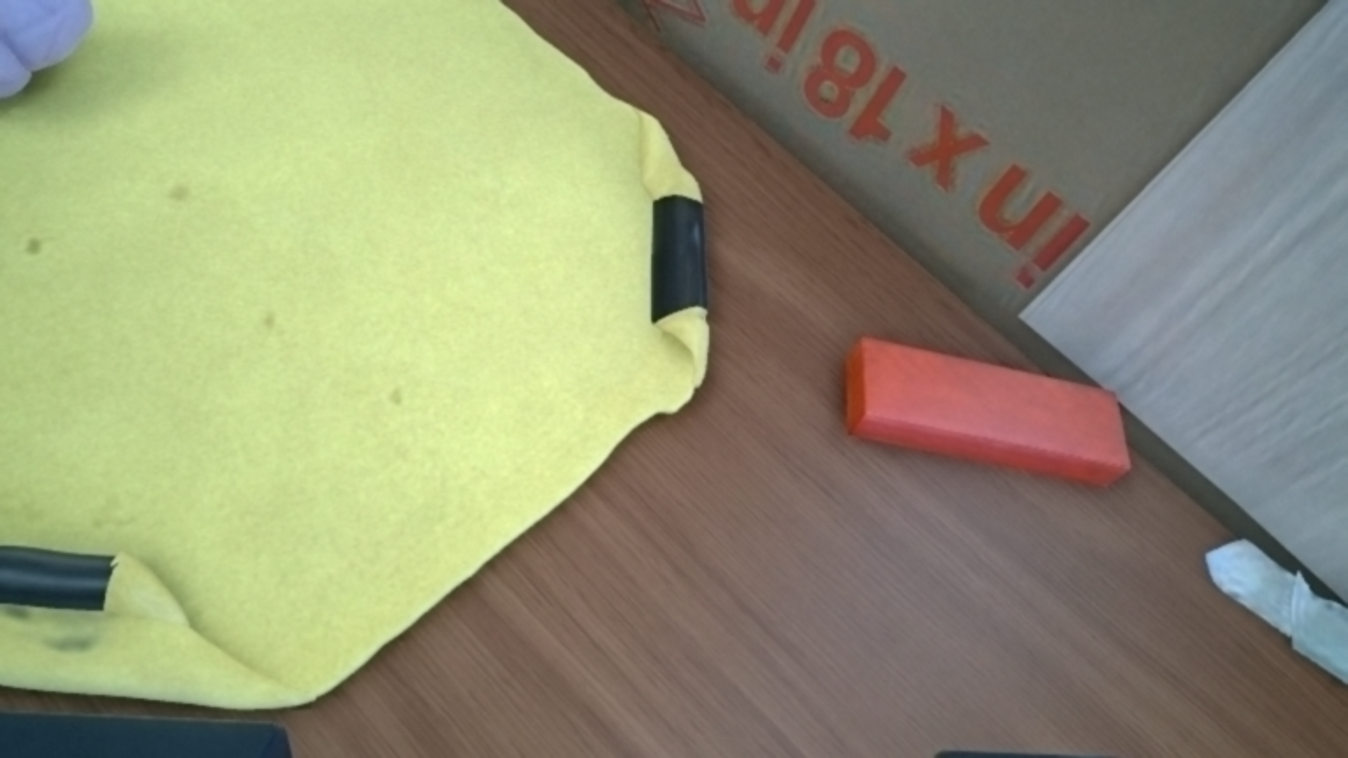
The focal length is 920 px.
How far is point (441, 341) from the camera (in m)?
0.259
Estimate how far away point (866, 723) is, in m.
0.233
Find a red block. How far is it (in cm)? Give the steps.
Location: (922, 392)
Opposite edges: (846, 383), (1124, 439)
Apparent span = sqrt((1124 - 846)^2 + (439 - 383)^2) = 284 px
Real span: about 8.9 cm
Distance from the camera = focal length * real span / apparent span = 920 * 8.9 / 284 = 28.8 cm
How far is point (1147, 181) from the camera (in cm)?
26.9
